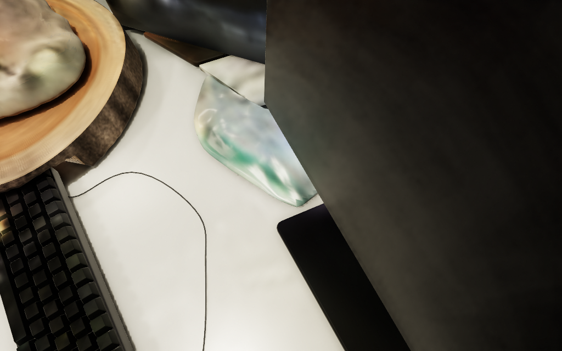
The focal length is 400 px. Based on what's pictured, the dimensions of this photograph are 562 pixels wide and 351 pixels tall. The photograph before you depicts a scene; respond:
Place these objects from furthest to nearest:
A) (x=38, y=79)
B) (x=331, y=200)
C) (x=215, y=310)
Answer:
(x=38, y=79), (x=215, y=310), (x=331, y=200)

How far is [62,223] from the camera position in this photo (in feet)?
1.536

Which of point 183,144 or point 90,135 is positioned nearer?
point 90,135

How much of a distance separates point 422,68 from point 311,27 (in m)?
0.119

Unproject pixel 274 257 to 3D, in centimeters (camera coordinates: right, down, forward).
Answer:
(-0.7, 9.7, 46.9)

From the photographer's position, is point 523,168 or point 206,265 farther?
point 206,265

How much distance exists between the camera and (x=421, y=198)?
24.2 cm

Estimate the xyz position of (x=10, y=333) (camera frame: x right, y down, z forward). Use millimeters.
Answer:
(-307, 179, 451)

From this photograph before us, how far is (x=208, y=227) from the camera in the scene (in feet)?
1.610

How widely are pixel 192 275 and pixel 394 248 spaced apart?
260 mm

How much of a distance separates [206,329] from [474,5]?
0.401 metres

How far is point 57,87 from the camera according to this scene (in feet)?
1.625

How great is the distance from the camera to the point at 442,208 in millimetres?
227

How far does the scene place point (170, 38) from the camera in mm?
615

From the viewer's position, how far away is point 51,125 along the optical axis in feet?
1.631

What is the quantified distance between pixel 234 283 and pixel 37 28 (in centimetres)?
41.4

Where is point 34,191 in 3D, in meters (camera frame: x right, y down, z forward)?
(-0.309, 0.020, 0.498)

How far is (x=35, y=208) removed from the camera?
1.574 feet

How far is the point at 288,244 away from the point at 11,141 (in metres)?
0.365

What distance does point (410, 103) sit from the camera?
8.62 inches

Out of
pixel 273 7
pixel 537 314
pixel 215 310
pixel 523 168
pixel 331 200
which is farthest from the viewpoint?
pixel 215 310

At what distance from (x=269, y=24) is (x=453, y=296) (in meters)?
0.273

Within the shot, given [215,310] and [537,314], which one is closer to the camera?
[537,314]
